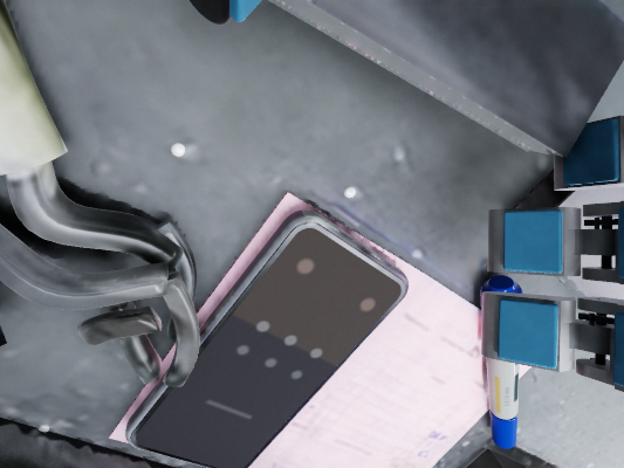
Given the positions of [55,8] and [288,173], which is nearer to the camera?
[55,8]

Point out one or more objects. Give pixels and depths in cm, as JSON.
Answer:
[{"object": "black phone", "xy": [266, 382], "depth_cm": 20.4}, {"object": "blue marker cap", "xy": [504, 429], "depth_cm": 27.1}]

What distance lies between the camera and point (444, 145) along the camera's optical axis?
188 mm

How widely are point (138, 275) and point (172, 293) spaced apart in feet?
0.047

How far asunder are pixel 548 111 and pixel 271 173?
10.6 centimetres

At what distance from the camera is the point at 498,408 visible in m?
0.262

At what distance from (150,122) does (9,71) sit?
4.5 centimetres

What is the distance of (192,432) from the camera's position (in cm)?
20.6

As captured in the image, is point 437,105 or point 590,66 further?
point 437,105

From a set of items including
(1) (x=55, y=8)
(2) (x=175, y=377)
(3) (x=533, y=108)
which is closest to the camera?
(1) (x=55, y=8)

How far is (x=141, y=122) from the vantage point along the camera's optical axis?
0.491ft

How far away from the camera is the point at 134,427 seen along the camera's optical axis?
19.6cm

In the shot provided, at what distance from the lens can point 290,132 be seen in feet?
0.547

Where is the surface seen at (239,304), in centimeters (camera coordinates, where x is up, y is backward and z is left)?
(-3.1, -18.0, 3.2)

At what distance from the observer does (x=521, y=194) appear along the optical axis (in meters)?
0.212

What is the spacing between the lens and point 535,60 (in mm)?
144

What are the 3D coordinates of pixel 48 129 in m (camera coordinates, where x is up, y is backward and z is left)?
(0.034, -0.129, 0.086)

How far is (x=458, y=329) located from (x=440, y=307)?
0.023m
